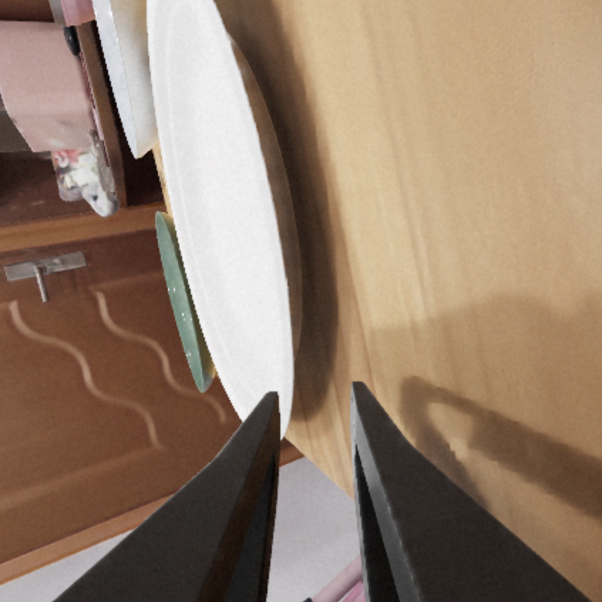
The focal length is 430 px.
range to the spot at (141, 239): 1.398 metres
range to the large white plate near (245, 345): 0.284 metres
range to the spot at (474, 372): 0.088 metres
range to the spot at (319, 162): 0.130 metres
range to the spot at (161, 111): 0.280 metres
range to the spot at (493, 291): 0.078 metres
